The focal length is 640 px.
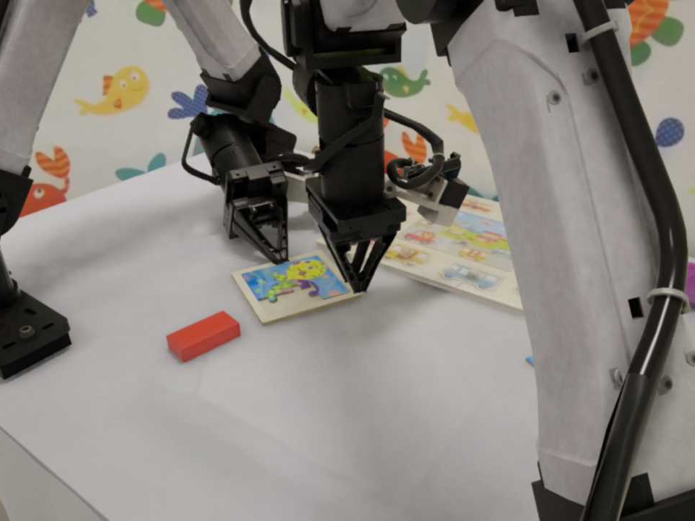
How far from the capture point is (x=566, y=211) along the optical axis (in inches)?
9.08

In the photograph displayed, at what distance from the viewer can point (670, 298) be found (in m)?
0.212

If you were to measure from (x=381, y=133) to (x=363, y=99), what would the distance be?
0.153 ft

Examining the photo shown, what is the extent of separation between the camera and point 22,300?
2.057 feet

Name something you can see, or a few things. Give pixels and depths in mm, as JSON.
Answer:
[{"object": "wooden puzzle tray", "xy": [293, 301], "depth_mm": 656}, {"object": "red block", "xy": [229, 329], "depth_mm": 599}]

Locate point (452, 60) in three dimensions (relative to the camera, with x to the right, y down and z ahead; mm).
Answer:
(46, -87, 274)

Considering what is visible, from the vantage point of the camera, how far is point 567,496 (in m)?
0.241

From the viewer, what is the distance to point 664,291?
8.35 inches

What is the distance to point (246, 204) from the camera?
724mm

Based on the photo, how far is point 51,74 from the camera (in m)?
0.586

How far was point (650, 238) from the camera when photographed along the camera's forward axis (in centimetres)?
23.5

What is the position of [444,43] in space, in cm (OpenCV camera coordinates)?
(4.3, -9.6, 27.9)

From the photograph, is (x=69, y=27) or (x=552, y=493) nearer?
(x=552, y=493)

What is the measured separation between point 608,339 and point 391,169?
0.357 m

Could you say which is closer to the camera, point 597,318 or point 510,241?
point 597,318

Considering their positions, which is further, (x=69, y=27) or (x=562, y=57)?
(x=69, y=27)

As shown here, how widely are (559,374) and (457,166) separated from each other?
372 millimetres

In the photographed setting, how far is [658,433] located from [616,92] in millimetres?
124
